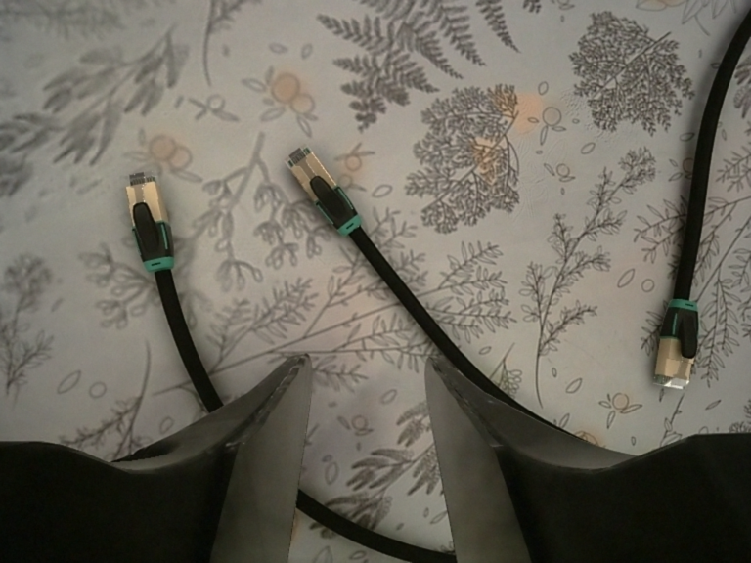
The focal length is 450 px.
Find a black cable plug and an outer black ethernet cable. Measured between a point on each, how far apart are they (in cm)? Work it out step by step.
Black cable plug: pixel (152, 219), depth ≈ 17.3 cm
Outer black ethernet cable: pixel (397, 546), depth ≈ 18.5 cm
Gap in the image plane ≈ 16.4 cm
Depth gap = 18.5 − 17.3 = 1.2 cm
Total distance = √(gap in the image plane² + depth gap²) = √(16.4² + 1.2²) = 16.4 cm
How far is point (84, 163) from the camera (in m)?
0.184
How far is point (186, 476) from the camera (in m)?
0.061
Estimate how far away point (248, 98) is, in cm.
19.3
